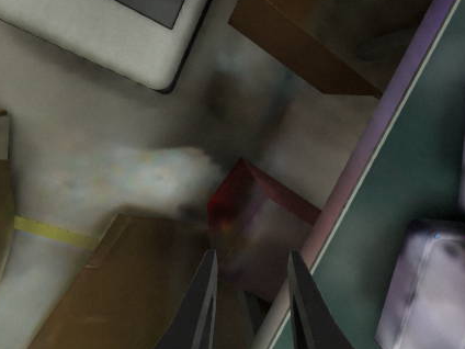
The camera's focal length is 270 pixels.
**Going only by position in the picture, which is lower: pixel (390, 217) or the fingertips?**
the fingertips

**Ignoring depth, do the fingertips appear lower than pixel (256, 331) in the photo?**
no

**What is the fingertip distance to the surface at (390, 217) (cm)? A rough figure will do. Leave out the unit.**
13

